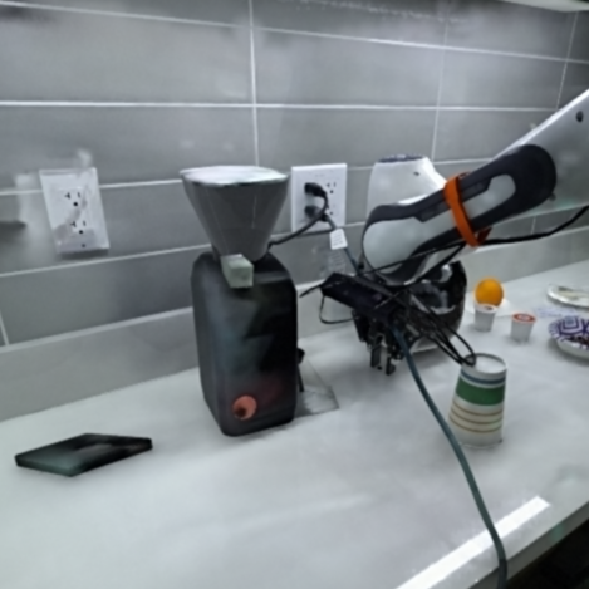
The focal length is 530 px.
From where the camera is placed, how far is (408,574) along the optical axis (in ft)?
1.65

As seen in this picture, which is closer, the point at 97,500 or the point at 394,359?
the point at 97,500

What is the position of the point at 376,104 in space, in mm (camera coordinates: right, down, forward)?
(151, -335, 990)

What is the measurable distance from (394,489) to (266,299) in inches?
11.30

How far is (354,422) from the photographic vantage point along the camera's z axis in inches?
29.96

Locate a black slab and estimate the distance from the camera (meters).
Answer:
(60,459), 0.673 meters

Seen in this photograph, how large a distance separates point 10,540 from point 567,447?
69.8cm

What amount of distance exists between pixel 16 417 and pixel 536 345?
35.52 inches

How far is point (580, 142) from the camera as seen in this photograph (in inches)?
19.31

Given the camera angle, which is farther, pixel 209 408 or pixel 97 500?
pixel 209 408

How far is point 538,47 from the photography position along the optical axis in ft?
3.83

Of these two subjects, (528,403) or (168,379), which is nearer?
(528,403)

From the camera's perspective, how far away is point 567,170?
0.50 metres

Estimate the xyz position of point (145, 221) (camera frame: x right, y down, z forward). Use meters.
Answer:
(-0.217, -0.102, 0.831)

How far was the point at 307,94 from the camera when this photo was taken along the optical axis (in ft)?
2.99

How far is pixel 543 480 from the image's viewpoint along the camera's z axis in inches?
24.71

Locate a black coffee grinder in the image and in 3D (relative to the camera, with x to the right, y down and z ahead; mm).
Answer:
(243, 402), at (-67, 147, 704)

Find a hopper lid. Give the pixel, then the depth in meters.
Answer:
[221,175], 0.658 meters

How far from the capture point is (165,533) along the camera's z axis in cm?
57.0

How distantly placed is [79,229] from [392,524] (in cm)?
57.0
